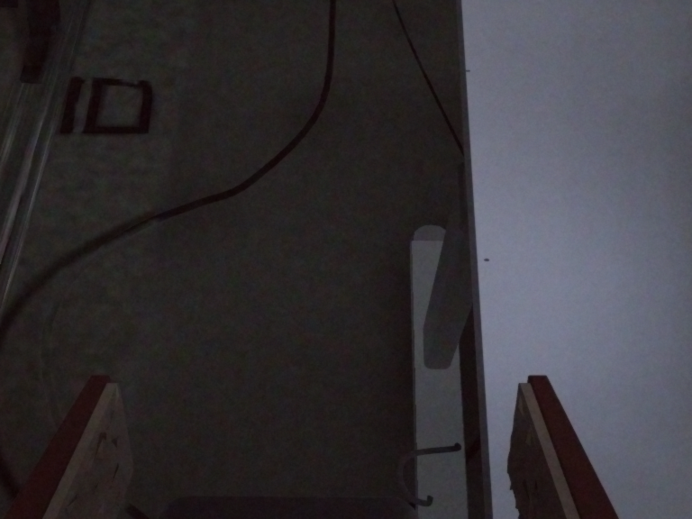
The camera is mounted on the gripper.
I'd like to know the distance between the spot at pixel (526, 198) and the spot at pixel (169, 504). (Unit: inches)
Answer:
It's about 13.5 in.
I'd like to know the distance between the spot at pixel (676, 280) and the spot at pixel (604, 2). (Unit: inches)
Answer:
It's about 7.5 in.
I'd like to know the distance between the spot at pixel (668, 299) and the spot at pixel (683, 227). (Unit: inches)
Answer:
It's about 1.7 in.
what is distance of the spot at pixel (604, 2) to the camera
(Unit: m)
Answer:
Estimated at 0.451 m.
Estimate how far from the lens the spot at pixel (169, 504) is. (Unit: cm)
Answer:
It's roughly 6.5 cm from the lens.
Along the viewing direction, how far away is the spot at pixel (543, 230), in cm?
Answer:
37.7 cm from the camera.
